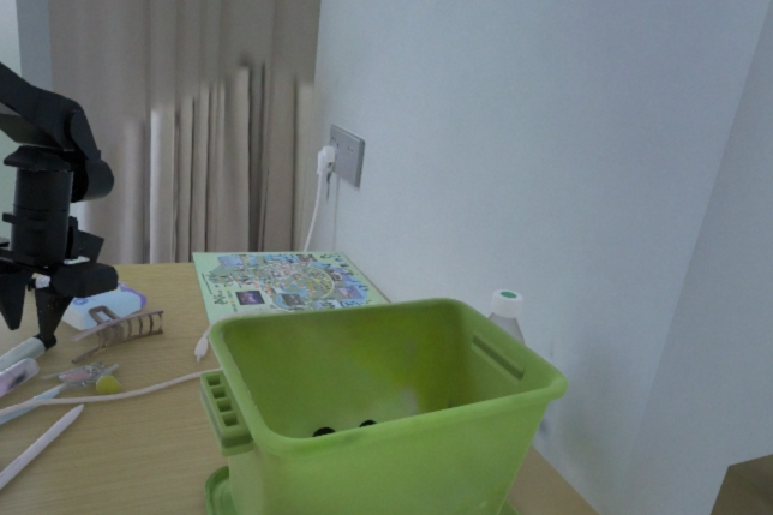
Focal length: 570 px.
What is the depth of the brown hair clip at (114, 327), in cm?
76.0
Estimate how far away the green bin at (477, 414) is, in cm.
44.0
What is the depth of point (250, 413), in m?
0.376
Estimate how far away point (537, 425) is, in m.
0.474
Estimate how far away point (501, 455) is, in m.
0.468
